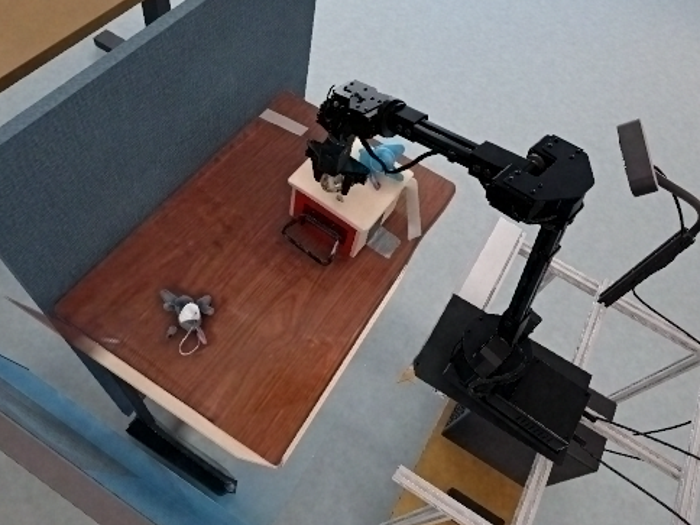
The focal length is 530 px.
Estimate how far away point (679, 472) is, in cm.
82.4
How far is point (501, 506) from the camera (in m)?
1.265
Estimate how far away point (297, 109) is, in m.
1.061
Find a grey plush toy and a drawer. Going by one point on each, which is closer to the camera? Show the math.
Grey plush toy: pixel (191, 311), depth ≈ 76.6 cm
Drawer: pixel (337, 236), depth ≈ 86.8 cm
Comparison: 76.6 < 86.8
Closer to the camera: grey plush toy
